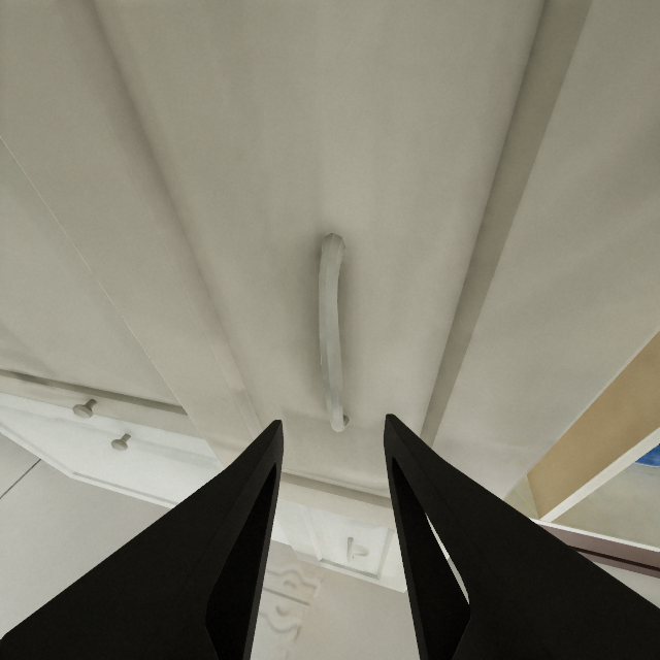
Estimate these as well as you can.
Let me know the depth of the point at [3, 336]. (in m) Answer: 0.265
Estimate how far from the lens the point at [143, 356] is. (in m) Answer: 0.231
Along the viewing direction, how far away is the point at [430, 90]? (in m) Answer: 0.059
